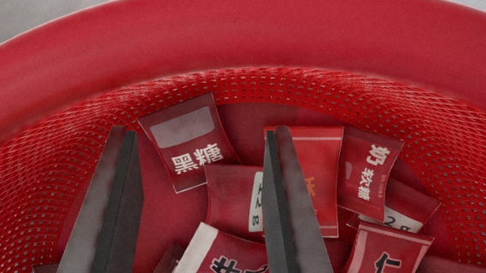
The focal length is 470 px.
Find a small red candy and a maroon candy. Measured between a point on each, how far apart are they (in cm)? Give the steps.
Small red candy: at (371, 162), depth: about 23.4 cm
Maroon candy: at (203, 133), depth: about 23.4 cm
Offset in the image plane: about 8.5 cm
Depth offset = 23.4 - 23.4 = 0.0 cm
Distance = sqrt(offset in the image plane^2 + depth offset^2) = sqrt(8.5^2 + 0.0^2) = 8.5 cm
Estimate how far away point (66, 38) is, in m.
0.122
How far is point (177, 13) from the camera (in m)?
0.119
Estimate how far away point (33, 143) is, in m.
0.177
